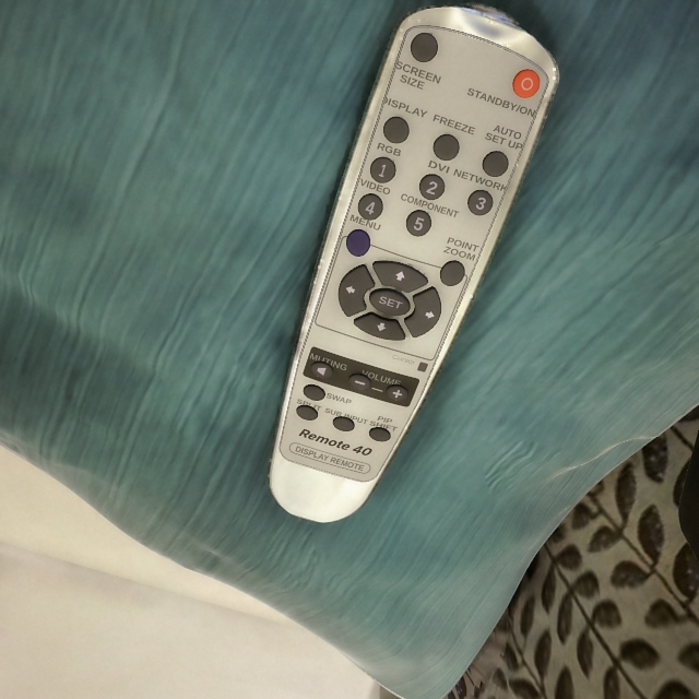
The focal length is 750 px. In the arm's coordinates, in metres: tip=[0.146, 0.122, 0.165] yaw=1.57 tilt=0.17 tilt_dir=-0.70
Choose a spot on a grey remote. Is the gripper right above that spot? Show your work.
Grey remote: at (386, 319)
Going straight down, the gripper lands at: (401, 47)
Gap right in the image ~ -0.001 m
Gap up in the image ~ -0.071 m
Image right, in the arm's axes = (cos(yaw), sin(yaw)) = (cos(1.57), sin(1.57)) = (0.001, 1.000)
Image up, in the arm's axes = (-sin(yaw), cos(yaw)) = (-1.000, 0.001)
Move = gap right * image right + gap up * image up = -0.001 * (0.001, 1.000) + (-0.071) * (-1.000, 0.001) = (0.071, -0.001) m
Goal = tip + move = (0.146, 0.122) + (0.071, -0.001) = (0.217, 0.121) m
Length of the move = sqrt(0.071**2 + (-0.001)**2) = 0.071 m
Lined up (within 0.02 m)? 0.071 >= 0.02, so no
